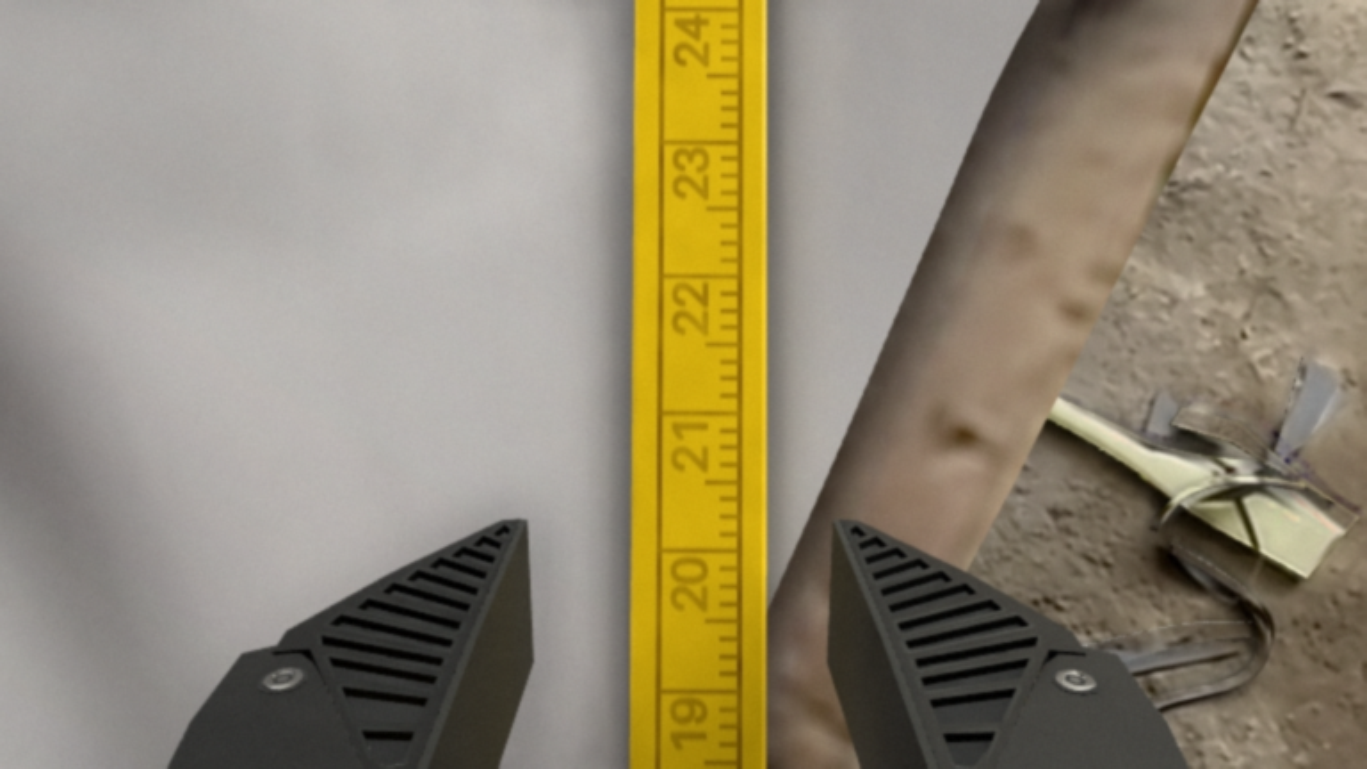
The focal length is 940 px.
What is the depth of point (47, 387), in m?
0.18
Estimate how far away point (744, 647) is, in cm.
17.3
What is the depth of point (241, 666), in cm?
11.6
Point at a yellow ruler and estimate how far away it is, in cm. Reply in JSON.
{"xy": [707, 331], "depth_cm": 17.6}
